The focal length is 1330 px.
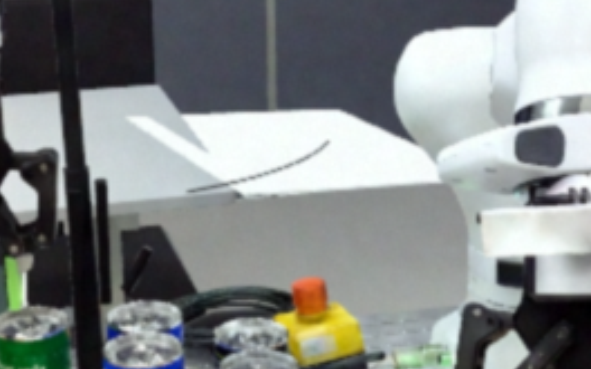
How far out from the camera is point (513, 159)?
0.719 meters

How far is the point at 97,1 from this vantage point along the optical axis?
254.0 centimetres

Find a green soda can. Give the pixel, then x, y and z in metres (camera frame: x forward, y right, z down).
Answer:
(30, 354), at (0.875, -0.176, 0.113)

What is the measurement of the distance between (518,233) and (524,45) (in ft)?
0.500

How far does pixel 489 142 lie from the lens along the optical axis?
0.722 metres

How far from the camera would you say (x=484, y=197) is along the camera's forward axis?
1187 millimetres

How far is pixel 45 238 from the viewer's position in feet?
2.781

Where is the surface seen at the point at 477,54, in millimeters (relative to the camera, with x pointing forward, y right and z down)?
(1156, 158, -112)

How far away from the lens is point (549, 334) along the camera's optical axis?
74.9 cm

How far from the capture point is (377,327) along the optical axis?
5.108 feet

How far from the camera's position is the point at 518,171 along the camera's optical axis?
28.63 inches

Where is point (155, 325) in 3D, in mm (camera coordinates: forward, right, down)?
(898, -95, 96)
